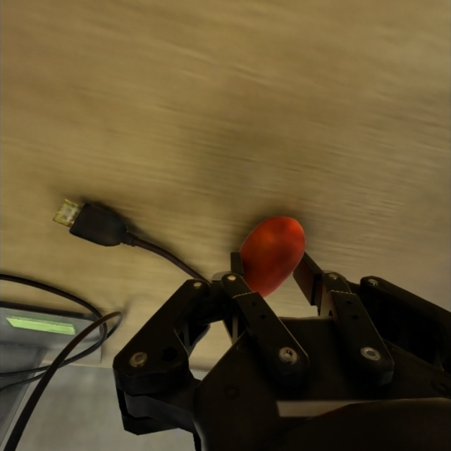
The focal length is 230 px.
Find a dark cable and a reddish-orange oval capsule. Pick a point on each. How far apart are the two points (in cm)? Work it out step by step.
Dark cable: pixel (17, 434), depth: about 12.0 cm
Reddish-orange oval capsule: pixel (260, 248), depth: about 13.8 cm
Offset across the image: about 16.3 cm
Depth offset = 13.8 - 12.0 = 1.8 cm
Straight-line distance = sqrt(offset across the image^2 + depth offset^2) = sqrt(16.3^2 + 1.8^2) = 16.4 cm
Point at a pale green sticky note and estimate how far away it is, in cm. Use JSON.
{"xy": [61, 326], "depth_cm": 26.5}
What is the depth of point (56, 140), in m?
0.11
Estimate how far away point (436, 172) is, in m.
0.12
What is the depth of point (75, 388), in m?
0.49
